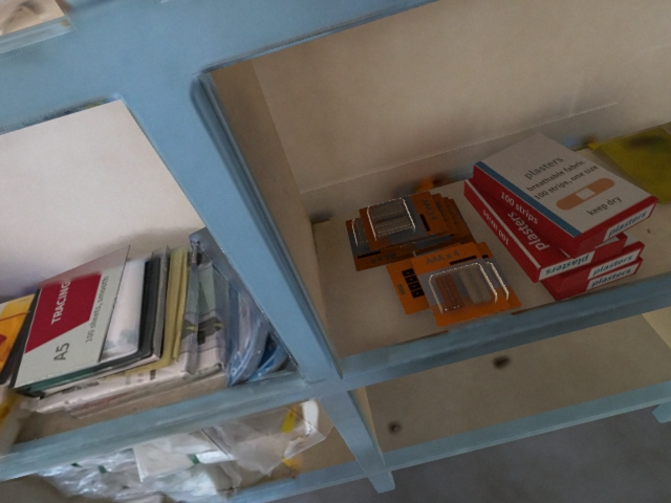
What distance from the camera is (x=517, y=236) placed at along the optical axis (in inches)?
17.18

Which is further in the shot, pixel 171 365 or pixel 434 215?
pixel 434 215

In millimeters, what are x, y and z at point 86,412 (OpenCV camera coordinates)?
(-305, 197, 486)

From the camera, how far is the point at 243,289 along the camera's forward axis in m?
0.485

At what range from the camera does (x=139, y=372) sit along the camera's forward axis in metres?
0.477

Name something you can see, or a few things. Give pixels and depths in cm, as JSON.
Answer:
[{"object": "plaster box", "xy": [539, 189], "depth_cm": 44.0}, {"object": "battery pack", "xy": [392, 218], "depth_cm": 53.1}]

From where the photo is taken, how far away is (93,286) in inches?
20.77

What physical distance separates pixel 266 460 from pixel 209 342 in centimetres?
33.0

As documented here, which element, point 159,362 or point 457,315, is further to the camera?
point 159,362

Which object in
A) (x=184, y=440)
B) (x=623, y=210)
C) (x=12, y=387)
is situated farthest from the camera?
(x=184, y=440)

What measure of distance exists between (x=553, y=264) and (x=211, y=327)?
40.3 centimetres

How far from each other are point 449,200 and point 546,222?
0.183 m

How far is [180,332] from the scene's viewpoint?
49.1 cm

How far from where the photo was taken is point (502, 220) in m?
0.455

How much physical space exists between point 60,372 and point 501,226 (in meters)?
0.537

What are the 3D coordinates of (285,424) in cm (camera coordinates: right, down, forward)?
(-8.0, 27.9, 63.8)

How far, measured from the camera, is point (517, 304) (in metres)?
0.452

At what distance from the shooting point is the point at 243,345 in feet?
1.522
